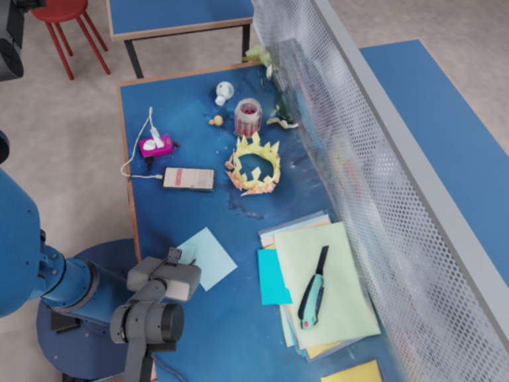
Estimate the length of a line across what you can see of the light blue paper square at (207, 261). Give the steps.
Physical span ≈ 14.8 cm
Opposite edges: (190, 238), (221, 279)
Apparent span = √((221 - 190)² + (279 - 238)²) = 51 px
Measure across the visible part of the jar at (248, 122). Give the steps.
Physical span ≈ 13.3 cm
Opposite edges: (248, 98), (248, 139)
Apparent span = 139 - 98 = 41 px
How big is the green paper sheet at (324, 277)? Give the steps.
Physical span ≈ 30.3 cm
Opposite edges: (313, 227), (340, 341)
Apparent span = √((340 - 313)² + (341 - 227)²) = 117 px
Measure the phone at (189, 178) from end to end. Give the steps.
Physical span ≈ 16.0 cm
Opposite edges: (162, 177), (213, 179)
Apparent span = √((213 - 162)² + (179 - 177)²) = 51 px
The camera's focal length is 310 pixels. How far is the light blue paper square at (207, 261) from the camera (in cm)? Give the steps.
Depth = focal length · physical span / apparent span = 310 · 14.8 / 51 = 90.0 cm
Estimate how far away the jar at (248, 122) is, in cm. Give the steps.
Depth = focal length · physical span / apparent span = 310 · 13.3 / 41 = 100.6 cm
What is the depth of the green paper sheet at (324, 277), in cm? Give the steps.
Depth = focal length · physical span / apparent span = 310 · 30.3 / 117 = 80.3 cm
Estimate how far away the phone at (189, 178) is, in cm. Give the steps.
Depth = focal length · physical span / apparent span = 310 · 16.0 / 51 = 97.3 cm
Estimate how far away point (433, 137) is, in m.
1.10
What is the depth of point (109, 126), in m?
1.96
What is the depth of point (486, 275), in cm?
49.3
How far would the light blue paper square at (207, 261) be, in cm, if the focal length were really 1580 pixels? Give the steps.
Depth = focal length · physical span / apparent span = 1580 · 14.8 / 51 = 458.5 cm
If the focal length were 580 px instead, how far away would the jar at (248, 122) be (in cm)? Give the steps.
Depth = focal length · physical span / apparent span = 580 · 13.3 / 41 = 188.1 cm
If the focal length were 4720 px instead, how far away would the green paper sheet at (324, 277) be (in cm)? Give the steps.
Depth = focal length · physical span / apparent span = 4720 · 30.3 / 117 = 1222.4 cm
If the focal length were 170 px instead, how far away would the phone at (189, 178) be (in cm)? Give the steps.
Depth = focal length · physical span / apparent span = 170 · 16.0 / 51 = 53.3 cm
